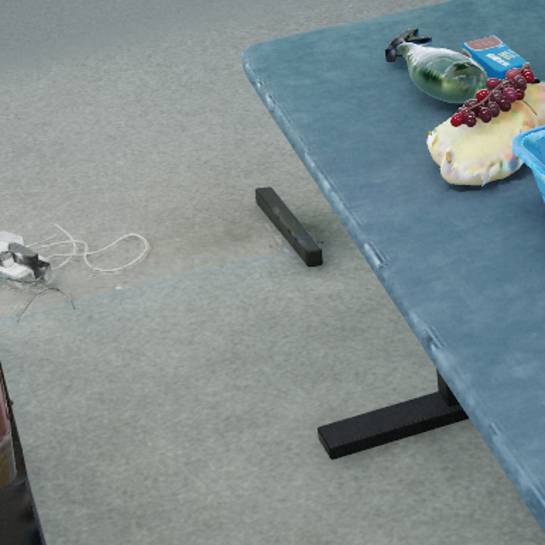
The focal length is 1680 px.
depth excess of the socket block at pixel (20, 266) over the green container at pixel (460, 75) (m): 1.22
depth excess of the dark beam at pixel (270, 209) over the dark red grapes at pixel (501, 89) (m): 1.43
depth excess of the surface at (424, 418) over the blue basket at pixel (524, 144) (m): 0.86
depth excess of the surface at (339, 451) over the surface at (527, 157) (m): 0.88
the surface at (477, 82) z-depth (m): 2.38
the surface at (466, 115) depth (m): 2.20
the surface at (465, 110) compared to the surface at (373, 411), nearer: surface at (465, 110)
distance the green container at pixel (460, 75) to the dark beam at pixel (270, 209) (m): 1.33
